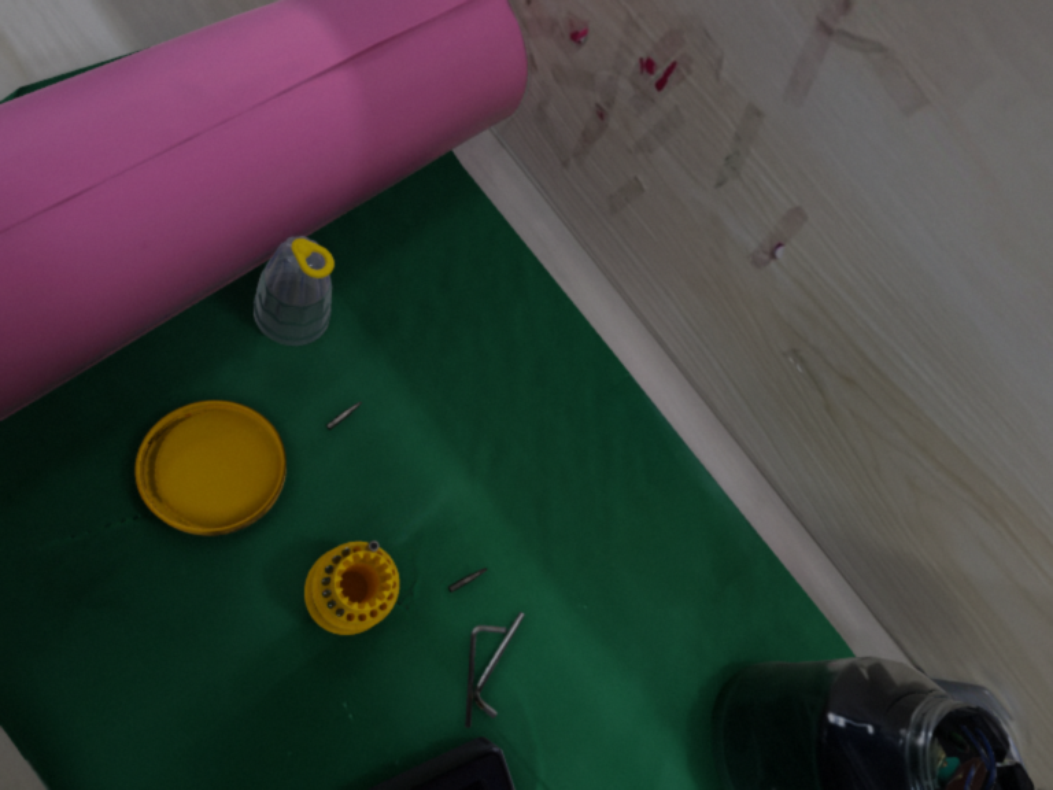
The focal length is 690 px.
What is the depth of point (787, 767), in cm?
40.0
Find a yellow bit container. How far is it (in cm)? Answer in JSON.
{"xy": [373, 586], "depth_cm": 40.0}
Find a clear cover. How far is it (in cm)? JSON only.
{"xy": [303, 306], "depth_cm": 41.6}
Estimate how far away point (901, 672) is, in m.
0.402
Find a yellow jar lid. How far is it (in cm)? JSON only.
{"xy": [189, 473], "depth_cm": 40.6}
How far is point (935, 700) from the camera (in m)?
0.373
